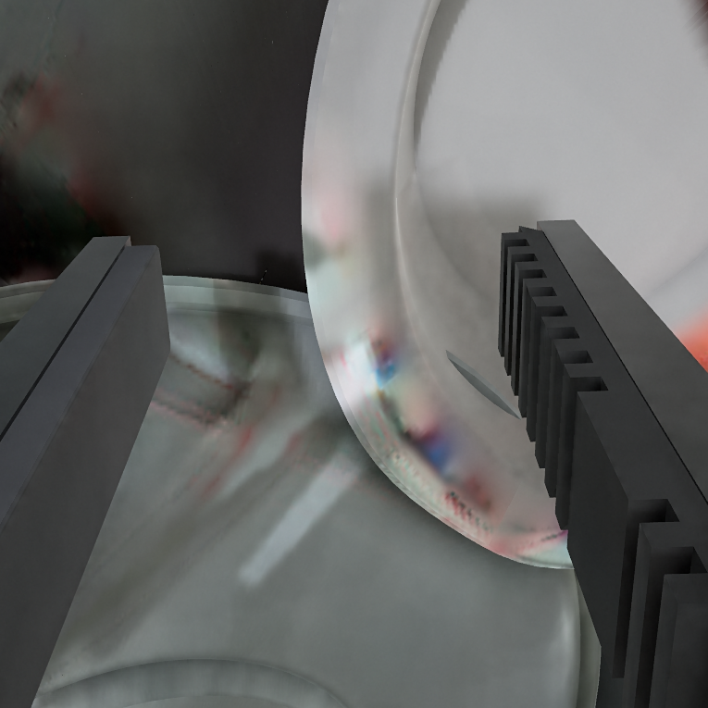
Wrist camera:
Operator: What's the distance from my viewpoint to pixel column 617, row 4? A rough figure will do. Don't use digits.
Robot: eighteen centimetres
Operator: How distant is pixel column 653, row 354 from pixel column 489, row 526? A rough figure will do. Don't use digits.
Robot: eleven centimetres
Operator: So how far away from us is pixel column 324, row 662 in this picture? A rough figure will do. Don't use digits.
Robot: seventeen centimetres
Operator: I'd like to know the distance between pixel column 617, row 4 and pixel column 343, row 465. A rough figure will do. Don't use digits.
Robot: ten centimetres
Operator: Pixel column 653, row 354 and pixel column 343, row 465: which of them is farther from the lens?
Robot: pixel column 343, row 465
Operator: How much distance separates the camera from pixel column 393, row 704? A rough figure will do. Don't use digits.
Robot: nineteen centimetres
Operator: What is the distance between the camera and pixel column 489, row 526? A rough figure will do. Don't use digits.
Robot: seventeen centimetres
